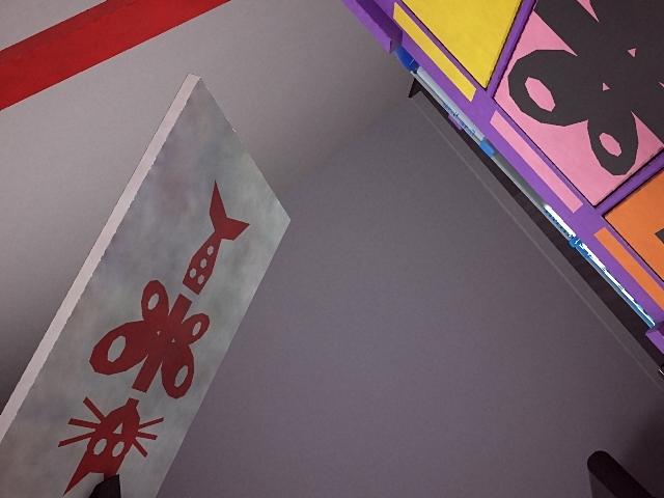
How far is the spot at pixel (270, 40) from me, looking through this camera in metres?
I'd say 1.363 m.
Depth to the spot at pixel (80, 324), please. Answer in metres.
About 0.199 m.
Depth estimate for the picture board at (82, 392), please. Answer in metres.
Around 0.213 m.
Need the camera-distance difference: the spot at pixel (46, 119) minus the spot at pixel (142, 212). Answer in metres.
The spot at pixel (46, 119) is farther by 0.848 m.
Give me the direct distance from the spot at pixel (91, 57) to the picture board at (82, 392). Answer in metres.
Around 0.093 m.
